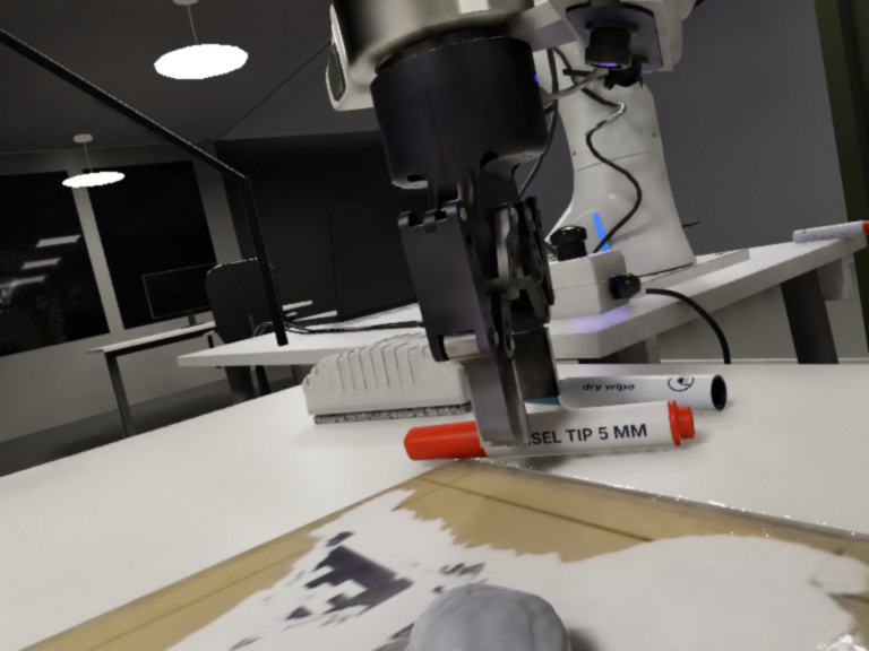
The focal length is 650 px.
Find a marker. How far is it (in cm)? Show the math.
Position in the image: (851, 229)
Opposite edges: (793, 237), (863, 227)
Size in the image = √((863 - 793)² + (237 - 227)²) = 71 px
Actual size ≈ 8.8 cm
Depth = focal length · actual size / size in the image = 650 · 8.8 / 71 = 80.6 cm
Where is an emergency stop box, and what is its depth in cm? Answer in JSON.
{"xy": [573, 281], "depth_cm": 63.6}
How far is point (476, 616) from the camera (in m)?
0.141
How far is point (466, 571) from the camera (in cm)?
21.0
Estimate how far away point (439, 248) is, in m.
0.245
